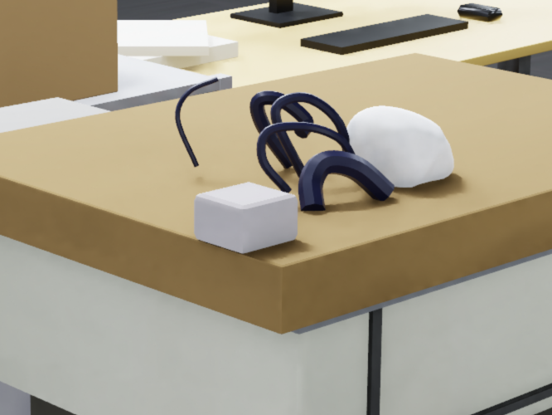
[request] the depth at the white case at (239, 205)?
[reply] The white case at (239, 205) sits about 100.7 centimeters away.
[request] the depth at the spot at pixel (485, 211)?
[reply] The spot at pixel (485, 211) sits about 109.9 centimeters away.
[request] the depth at the spot at pixel (359, 376)?
[reply] The spot at pixel (359, 376) sits about 106.6 centimeters away.
[request] the depth at the spot at pixel (453, 323)?
[reply] The spot at pixel (453, 323) sits about 111.5 centimeters away.
[request] the depth at the spot at pixel (268, 353)?
[reply] The spot at pixel (268, 353) sits about 104.4 centimeters away.
[request] the depth at the spot at pixel (211, 111)?
[reply] The spot at pixel (211, 111) sits about 132.6 centimeters away.
